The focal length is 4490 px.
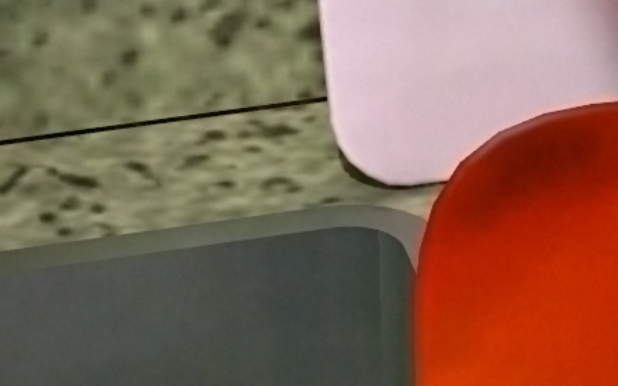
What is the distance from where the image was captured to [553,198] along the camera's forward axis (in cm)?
151.6

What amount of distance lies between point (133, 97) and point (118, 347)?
0.130 m

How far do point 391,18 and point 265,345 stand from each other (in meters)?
0.142

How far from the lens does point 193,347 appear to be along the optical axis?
5.944 ft

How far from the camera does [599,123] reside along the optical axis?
1.514m

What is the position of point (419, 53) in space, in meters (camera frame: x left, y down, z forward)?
(-0.044, -0.056, 1.813)

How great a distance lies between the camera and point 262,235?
5.894 ft

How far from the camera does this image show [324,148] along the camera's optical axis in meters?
1.862

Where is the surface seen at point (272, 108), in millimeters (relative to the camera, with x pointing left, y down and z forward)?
(15, -36, 1897)

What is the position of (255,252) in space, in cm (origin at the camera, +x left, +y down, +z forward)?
(2.1, 2.4, 179.8)

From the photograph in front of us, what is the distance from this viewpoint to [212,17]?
6.148 feet

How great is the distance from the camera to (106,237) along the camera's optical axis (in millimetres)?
1802

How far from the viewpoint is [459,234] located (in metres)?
1.516

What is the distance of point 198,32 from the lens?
1.876 metres
